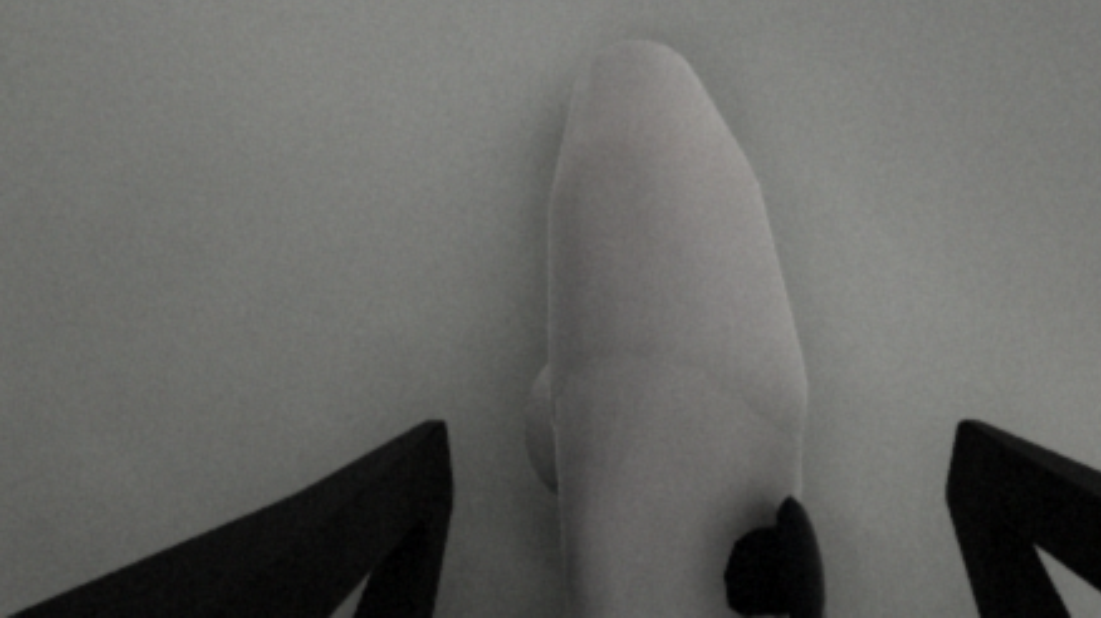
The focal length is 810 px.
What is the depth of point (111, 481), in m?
0.15
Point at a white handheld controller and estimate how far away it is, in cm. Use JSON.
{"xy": [687, 528], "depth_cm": 9.3}
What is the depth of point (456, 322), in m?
0.16
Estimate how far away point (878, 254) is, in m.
0.17
